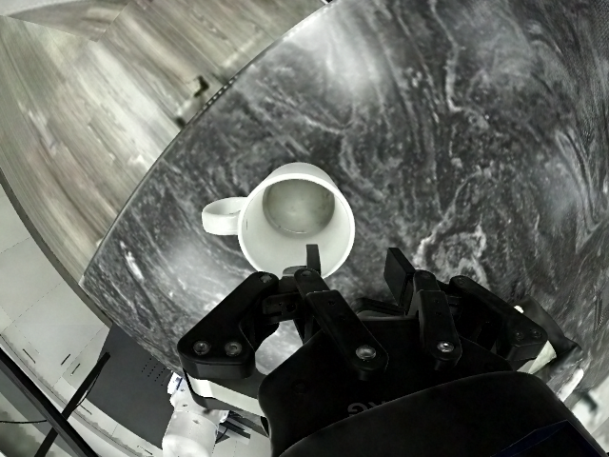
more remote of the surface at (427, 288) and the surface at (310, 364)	the surface at (427, 288)
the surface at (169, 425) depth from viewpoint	42 cm
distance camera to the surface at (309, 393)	6 cm
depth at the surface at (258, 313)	12 cm
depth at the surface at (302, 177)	17 cm
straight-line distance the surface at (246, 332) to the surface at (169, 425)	56 cm
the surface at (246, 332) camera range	10 cm
